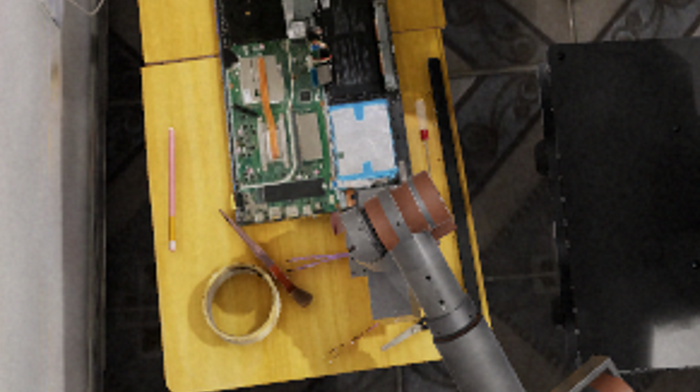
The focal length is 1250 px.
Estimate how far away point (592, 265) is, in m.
1.734
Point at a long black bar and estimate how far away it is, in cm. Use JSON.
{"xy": [463, 246], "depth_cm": 154.0}
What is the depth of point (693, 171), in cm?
178.0
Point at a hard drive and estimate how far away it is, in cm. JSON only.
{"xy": [374, 131], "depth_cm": 157.8}
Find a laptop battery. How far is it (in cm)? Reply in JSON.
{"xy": [354, 15], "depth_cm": 162.1}
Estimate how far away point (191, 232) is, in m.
1.547
